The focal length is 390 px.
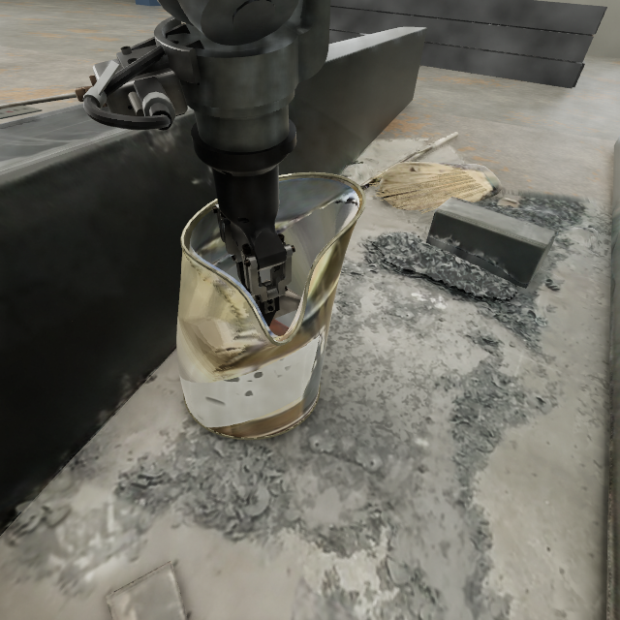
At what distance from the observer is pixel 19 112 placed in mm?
363

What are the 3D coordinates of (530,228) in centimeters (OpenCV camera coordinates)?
(38.7, -14.4, 69.2)

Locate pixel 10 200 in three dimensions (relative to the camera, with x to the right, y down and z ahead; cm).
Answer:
(-21.0, -7.7, 27.6)

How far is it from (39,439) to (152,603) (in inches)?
6.71

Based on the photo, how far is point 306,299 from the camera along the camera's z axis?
1.143ft

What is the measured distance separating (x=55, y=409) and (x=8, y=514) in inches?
3.70

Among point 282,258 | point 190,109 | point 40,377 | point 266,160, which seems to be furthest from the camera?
point 190,109

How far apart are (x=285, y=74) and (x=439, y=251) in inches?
21.43

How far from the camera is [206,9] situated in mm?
184

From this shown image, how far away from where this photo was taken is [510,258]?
0.685 m

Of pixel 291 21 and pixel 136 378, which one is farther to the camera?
pixel 136 378

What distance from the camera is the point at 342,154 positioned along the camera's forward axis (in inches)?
39.82

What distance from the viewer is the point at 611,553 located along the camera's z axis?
0.349 metres

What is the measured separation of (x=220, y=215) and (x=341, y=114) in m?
0.693

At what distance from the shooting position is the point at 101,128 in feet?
1.147

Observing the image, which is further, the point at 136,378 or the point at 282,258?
the point at 136,378

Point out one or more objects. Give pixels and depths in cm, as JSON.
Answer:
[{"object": "straw broom", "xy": [443, 183], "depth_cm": 94.1}]

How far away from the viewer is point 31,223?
295 mm
